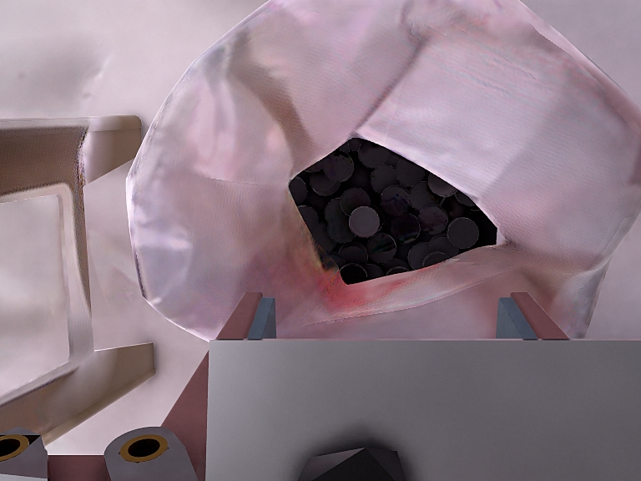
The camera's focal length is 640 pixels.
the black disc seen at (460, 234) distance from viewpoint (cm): 68.3
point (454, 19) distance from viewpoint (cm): 37.1
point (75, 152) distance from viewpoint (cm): 67.8
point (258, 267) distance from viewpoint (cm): 49.1
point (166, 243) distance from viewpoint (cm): 42.3
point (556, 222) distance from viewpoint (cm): 43.0
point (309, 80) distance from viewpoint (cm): 41.7
